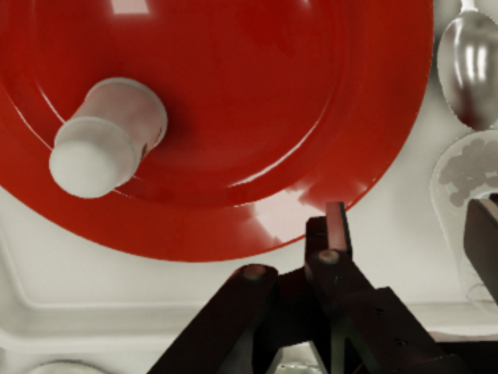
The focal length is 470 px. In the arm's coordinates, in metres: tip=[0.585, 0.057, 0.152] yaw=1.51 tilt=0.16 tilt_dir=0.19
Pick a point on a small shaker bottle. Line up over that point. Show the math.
Small shaker bottle: pixel (117, 113)
Going straight down, the gripper lands at: (360, 112)
Offset right in the picture ~ -0.123 m
Offset up in the picture ~ 0.014 m
Picture right, in the arm's axes = (cos(yaw), sin(yaw)) = (cos(1.51), sin(1.51)) = (0.061, 0.998)
Picture up, in the arm's axes = (-sin(yaw), cos(yaw)) = (-0.998, 0.061)
Move = offset right * picture right + offset up * picture up = -0.123 * (0.061, 0.998) + 0.014 * (-0.998, 0.061) = (-0.021, -0.122) m
Goal = tip + move = (0.585, 0.057) + (-0.021, -0.122) = (0.564, -0.065) m
Length of the move = sqrt((-0.021)**2 + (-0.122)**2) = 0.124 m
Lined up already (within 0.02 m)? 0.124 >= 0.02, so no
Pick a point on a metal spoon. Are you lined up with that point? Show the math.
Metal spoon: pixel (485, 92)
Going straight down, the gripper lands at: (360, 112)
Offset right in the picture ~ 0.071 m
Offset up in the picture ~ 0.009 m
Picture right, in the arm's axes = (cos(yaw), sin(yaw)) = (cos(1.51), sin(1.51)) = (0.061, 0.998)
Picture up, in the arm's axes = (-sin(yaw), cos(yaw)) = (-0.998, 0.061)
Move = offset right * picture right + offset up * picture up = 0.071 * (0.061, 0.998) + 0.009 * (-0.998, 0.061) = (-0.005, 0.071) m
Goal = tip + move = (0.585, 0.057) + (-0.005, 0.071) = (0.580, 0.128) m
Length of the move = sqrt((-0.005)**2 + 0.071**2) = 0.071 m
Lined up (within 0.02 m)? 0.071 >= 0.02, so no
